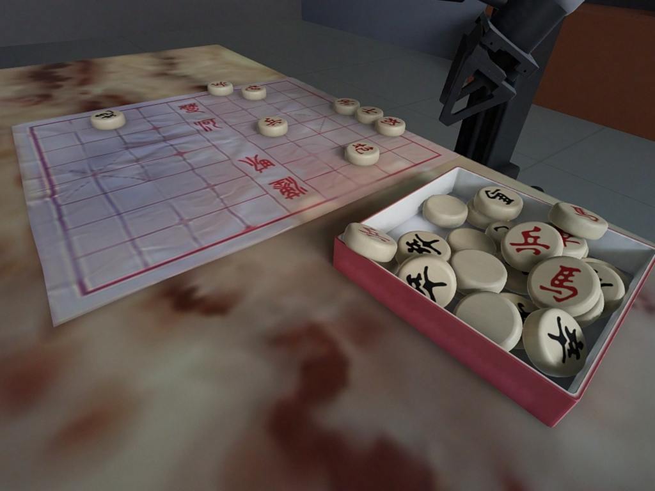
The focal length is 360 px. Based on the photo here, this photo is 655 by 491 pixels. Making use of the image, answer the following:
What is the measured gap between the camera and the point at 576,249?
1.020 ft

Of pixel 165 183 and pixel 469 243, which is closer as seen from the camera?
pixel 469 243

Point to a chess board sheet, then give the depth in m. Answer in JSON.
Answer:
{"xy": [191, 206], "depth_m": 0.396}

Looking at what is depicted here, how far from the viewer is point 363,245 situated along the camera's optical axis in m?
0.286

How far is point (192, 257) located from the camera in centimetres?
33.3

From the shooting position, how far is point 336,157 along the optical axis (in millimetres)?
496

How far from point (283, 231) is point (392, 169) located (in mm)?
188

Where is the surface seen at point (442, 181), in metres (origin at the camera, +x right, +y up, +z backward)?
(0.129, 0.071, -0.407)

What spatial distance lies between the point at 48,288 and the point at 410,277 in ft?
0.968

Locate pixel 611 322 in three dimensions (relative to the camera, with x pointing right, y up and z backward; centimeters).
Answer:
(21.1, -5.7, -27.1)

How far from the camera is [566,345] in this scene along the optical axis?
0.245 meters

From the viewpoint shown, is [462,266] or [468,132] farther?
[468,132]

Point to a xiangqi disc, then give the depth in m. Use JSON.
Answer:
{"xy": [563, 342], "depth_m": 0.244}

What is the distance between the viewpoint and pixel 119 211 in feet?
1.263

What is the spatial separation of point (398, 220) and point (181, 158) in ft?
0.977

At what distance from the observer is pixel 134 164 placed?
1.520 feet

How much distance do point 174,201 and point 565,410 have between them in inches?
15.40

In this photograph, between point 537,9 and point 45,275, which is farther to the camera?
point 537,9

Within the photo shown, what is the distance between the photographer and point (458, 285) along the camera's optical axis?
0.934 ft
